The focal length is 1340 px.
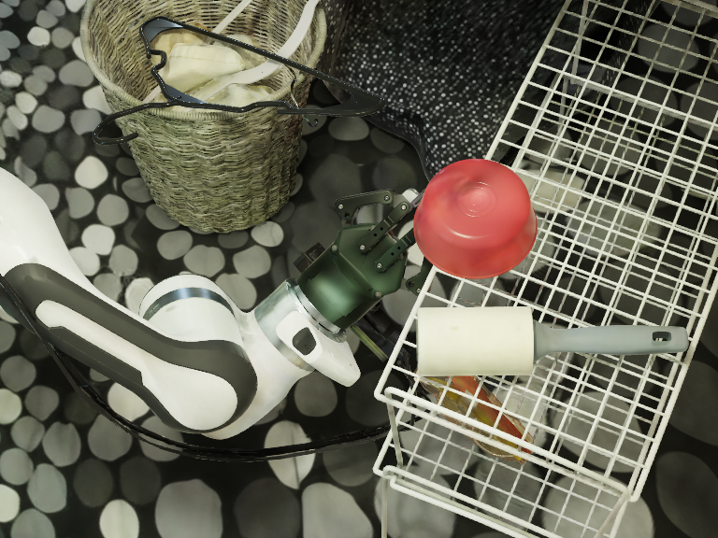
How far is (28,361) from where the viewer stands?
156.2 cm

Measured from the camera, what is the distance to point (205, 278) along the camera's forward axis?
1346 millimetres

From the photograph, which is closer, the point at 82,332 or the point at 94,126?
the point at 82,332

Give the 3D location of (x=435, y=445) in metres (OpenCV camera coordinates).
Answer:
(0.087, 0.201, 1.532)

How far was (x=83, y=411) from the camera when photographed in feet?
5.076

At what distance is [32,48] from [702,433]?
99.6cm

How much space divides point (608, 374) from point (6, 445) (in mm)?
701

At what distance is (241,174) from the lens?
1557 mm

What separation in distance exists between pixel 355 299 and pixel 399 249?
0.215ft

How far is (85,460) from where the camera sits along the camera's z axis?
1.518 meters

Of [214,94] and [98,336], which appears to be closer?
[98,336]

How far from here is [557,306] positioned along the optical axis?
5.368 ft

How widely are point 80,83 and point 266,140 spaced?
385 millimetres

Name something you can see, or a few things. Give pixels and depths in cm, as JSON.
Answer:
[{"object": "red bowl", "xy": [455, 206], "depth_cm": 124.6}, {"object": "black hanger", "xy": [372, 103], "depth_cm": 136.6}, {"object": "white lint roller", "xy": [503, 329], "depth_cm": 116.9}]

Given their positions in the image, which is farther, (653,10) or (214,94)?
(653,10)

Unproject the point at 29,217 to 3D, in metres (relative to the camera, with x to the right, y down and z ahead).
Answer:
(-0.293, -0.046, 1.191)

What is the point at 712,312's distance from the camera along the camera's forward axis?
1675 mm

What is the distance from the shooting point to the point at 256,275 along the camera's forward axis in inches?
64.39
